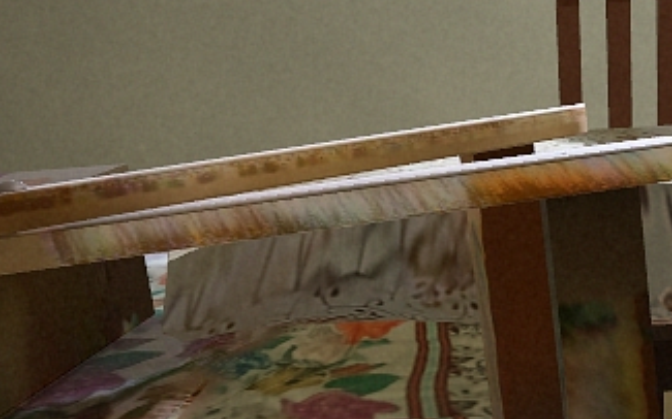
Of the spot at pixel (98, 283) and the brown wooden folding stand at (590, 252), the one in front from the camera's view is the brown wooden folding stand at (590, 252).
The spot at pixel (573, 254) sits 31.9 cm from the camera.
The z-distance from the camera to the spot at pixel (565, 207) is 31.7 cm.
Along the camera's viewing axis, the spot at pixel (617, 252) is 31.8 cm out.
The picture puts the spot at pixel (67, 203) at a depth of 32.7 cm.
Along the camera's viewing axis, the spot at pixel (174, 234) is 31.6 cm out.
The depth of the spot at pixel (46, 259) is 32.0 cm.
